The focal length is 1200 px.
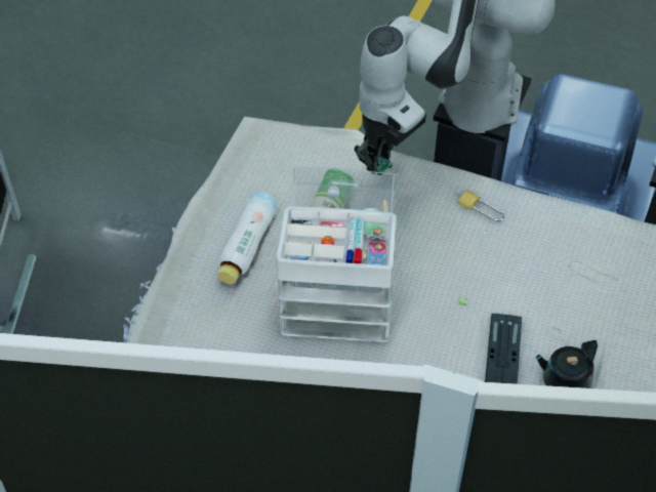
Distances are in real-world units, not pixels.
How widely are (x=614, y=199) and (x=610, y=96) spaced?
0.236m

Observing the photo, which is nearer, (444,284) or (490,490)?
(490,490)

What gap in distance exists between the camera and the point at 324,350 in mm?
2352

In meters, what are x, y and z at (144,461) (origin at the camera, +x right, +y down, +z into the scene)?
(-0.204, 0.239, 1.327)

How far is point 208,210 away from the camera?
2.564 metres

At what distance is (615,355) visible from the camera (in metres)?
2.342

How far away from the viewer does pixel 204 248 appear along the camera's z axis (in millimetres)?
2503

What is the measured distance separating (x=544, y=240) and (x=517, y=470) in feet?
4.350

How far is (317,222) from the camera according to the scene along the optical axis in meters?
2.260

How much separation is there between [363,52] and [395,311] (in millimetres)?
523

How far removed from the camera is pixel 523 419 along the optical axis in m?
1.155

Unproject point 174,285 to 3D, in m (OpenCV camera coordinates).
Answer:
(-0.313, 0.081, 2.446)

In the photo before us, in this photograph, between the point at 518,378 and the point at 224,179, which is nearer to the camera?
the point at 518,378

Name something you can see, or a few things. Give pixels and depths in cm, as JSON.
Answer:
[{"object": "black folded laptop stand", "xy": [499, 333], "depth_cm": 235.5}, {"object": "white drink bottle", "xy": [239, 251], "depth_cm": 242.3}, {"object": "green candy packet", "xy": [373, 233], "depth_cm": 226.1}, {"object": "black teapot", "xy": [582, 379], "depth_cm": 224.4}]

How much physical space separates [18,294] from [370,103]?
4.647 ft

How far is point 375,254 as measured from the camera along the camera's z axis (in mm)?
2215

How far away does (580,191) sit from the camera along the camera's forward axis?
2775 mm

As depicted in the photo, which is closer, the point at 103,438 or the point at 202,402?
the point at 202,402
